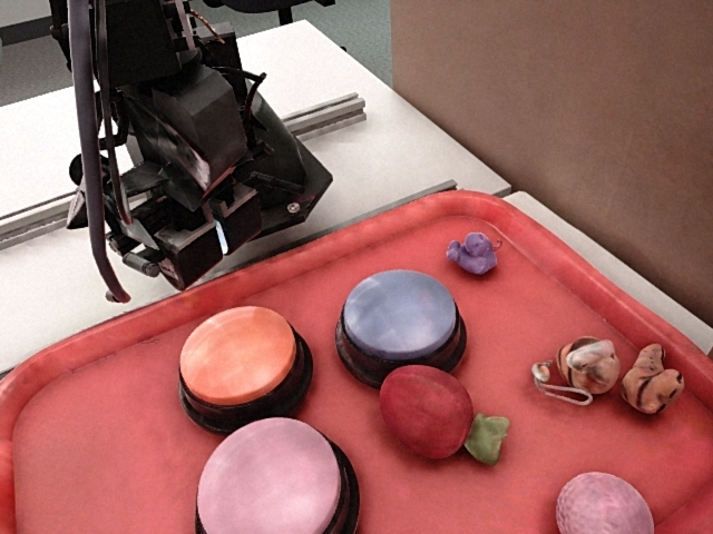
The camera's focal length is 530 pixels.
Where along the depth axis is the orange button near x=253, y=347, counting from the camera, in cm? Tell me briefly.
Approximately 31.9cm.

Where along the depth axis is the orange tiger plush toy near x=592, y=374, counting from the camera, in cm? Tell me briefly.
Close to 30.3cm.

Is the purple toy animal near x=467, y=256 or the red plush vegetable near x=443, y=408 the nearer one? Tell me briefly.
The red plush vegetable.

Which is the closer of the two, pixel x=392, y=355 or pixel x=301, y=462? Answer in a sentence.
That's pixel x=301, y=462.

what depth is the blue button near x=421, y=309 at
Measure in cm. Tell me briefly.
Roughly 33.1cm from the viewpoint.

